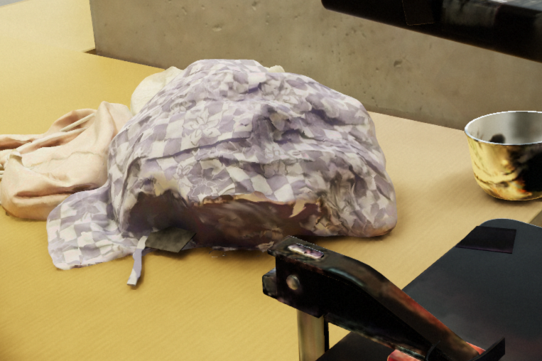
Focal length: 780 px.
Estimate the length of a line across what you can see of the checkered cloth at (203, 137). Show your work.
True size ≈ 17.2 cm
Endpoints: (189, 65), (227, 250)
Apparent size = √((227 − 189)² + (250 − 65)²) = 189 px
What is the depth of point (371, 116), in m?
0.883
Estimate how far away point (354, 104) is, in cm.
67.1
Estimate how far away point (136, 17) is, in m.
1.145
